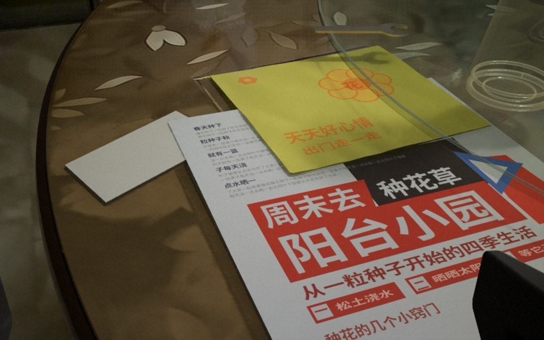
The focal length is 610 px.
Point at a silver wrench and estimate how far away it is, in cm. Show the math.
Position in the image: (387, 29)
Edge pixels: (313, 29), (392, 29)
Size in pixels = 392 - 313 = 79 px
True size ≈ 6.5 cm
Depth = focal length × true size / size in pixels = 610 × 6.5 / 79 = 50.2 cm
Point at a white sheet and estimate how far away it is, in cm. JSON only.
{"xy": [130, 159], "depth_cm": 38.6}
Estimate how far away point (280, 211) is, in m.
0.35
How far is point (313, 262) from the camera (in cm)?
31.3
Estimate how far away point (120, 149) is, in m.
0.40
